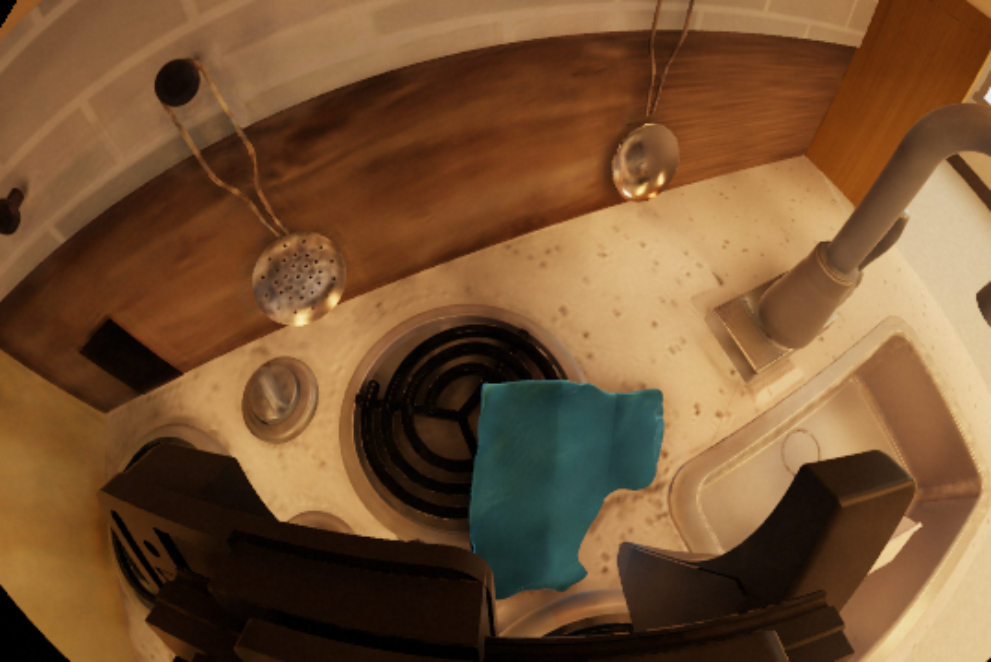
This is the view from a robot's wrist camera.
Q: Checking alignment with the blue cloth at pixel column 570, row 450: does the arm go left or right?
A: right
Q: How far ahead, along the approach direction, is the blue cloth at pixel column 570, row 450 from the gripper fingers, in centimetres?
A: 4.0
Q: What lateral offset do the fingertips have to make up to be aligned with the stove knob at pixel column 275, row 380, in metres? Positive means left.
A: 0.142
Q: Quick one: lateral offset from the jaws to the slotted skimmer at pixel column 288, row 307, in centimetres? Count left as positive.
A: 12.6
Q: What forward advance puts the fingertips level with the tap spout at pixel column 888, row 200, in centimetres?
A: 2.6
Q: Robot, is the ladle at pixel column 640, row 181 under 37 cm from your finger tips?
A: Yes.
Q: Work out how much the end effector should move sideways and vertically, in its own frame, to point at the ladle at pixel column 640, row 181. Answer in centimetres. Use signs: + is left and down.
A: [-7.4, -13.7]
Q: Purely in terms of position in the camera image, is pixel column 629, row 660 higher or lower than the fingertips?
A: Lower.
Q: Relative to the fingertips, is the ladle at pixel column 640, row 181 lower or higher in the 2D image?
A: Higher.
